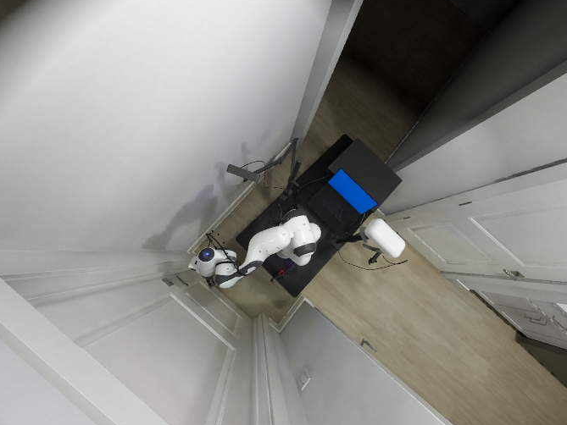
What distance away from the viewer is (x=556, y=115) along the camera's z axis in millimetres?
969

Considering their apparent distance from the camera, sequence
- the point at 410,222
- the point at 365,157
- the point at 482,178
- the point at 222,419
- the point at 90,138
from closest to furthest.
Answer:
the point at 90,138, the point at 222,419, the point at 482,178, the point at 365,157, the point at 410,222

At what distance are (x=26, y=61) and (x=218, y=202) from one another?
1.667m

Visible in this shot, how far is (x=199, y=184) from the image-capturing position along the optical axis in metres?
1.483

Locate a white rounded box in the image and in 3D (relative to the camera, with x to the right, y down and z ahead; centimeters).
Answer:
(376, 231), at (43.0, 8.4, 116.0)

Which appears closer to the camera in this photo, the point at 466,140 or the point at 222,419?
the point at 222,419

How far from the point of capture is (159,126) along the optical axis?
0.840 metres

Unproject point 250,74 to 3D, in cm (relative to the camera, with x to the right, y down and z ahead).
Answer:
(-13.2, -57.3, 105.0)

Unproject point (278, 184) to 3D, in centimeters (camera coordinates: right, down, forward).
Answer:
(-4.3, -30.3, 275.4)

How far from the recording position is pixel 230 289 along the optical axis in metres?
2.542

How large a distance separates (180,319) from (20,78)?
1.158 m

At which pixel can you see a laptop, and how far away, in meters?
(334, 211), 1.909 meters

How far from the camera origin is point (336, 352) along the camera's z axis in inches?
51.75

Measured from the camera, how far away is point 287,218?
1128 mm

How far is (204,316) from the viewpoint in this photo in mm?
1611

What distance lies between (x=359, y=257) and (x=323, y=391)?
1.704 meters

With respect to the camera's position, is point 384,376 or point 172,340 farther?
point 172,340

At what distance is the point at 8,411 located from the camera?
0.386 meters

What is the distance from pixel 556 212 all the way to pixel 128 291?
214.6cm
